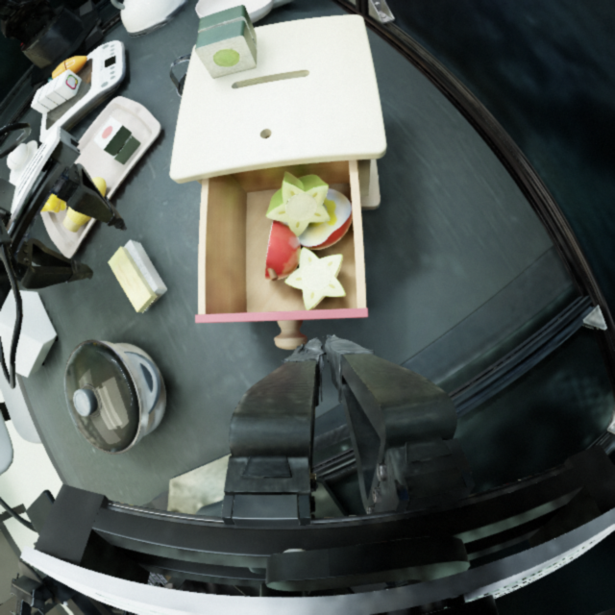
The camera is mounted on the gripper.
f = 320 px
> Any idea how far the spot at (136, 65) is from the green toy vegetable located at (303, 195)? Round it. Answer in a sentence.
The spot at (136, 65) and the green toy vegetable located at (303, 195) sit about 43 cm from each other.
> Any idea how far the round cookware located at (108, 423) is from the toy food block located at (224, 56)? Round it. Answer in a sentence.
The round cookware located at (108, 423) and the toy food block located at (224, 56) sit about 33 cm from each other.
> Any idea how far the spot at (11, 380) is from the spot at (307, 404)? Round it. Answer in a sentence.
The spot at (11, 380) and the spot at (307, 404) sit about 19 cm from each other.
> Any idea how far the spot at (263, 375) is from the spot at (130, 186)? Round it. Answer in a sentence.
The spot at (263, 375) and the spot at (130, 186) sit about 28 cm from each other.
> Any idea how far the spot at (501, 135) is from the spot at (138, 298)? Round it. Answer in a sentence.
The spot at (501, 135) and the spot at (138, 298) sit about 41 cm from each other.
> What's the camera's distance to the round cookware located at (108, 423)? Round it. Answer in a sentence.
From the lens, the round cookware located at (108, 423) is about 25 cm away.
